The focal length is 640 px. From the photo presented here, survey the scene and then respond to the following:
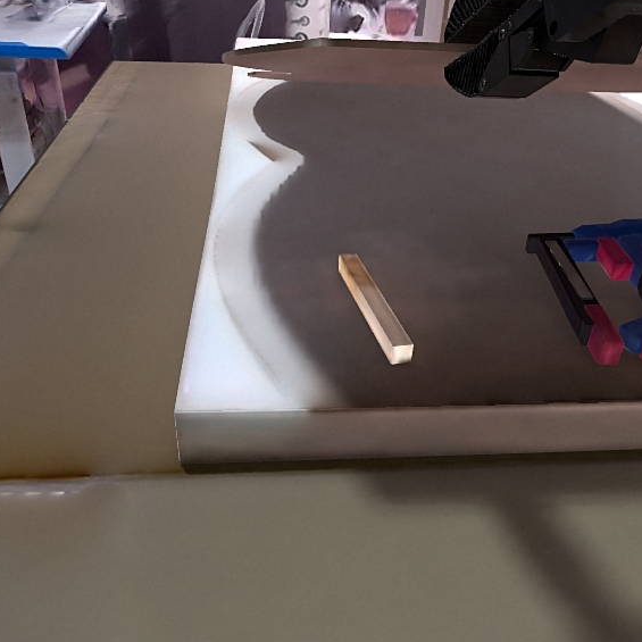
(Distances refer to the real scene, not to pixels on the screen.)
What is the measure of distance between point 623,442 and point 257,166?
58.0 centimetres

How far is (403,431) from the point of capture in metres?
0.48

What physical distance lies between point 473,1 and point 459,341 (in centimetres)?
27.9

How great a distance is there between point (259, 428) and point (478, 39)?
0.29 metres

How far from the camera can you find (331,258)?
65.5cm

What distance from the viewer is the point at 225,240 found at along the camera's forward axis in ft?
2.23

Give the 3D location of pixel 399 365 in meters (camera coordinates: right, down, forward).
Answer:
(0.062, 0.035, 0.506)

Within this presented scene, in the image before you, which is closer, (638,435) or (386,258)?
(638,435)

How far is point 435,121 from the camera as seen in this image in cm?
109.7

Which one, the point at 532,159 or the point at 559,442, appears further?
the point at 532,159

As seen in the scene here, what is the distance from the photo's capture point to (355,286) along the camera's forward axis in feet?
1.91

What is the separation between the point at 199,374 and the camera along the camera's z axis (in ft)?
1.60

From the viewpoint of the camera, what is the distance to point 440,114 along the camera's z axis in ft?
3.72

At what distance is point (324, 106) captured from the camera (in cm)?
114.2

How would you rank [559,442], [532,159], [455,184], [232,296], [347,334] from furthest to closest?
[532,159]
[455,184]
[232,296]
[347,334]
[559,442]

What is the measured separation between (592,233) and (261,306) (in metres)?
0.35

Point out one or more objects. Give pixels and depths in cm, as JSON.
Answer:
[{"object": "wooden batten", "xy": [383, 317], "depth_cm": 53.1}, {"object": "flat brown panel", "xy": [343, 47], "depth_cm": 34.0}]

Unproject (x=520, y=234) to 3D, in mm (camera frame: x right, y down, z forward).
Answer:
(227, -98, 723)
